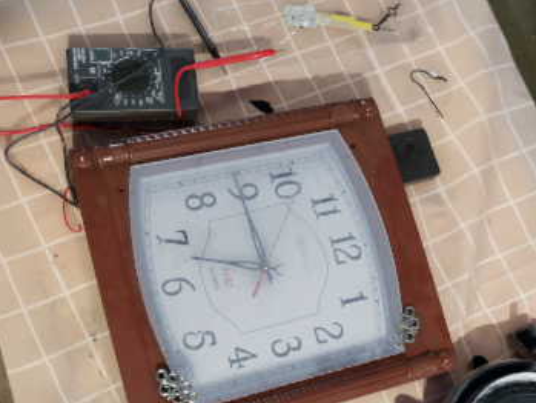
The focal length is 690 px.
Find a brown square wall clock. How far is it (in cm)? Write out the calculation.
Pixel: (215, 243)
Edges: (103, 305), (414, 220)
Apparent size = √((414 − 103)² + (305 − 220)²) = 322 px
True size ≈ 32.1 cm
Depth = focal length × true size ÷ apparent size = 690 × 32.1 ÷ 322 = 68.8 cm
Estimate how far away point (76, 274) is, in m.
0.663
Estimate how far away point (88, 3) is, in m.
0.716
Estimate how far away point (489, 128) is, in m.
0.774
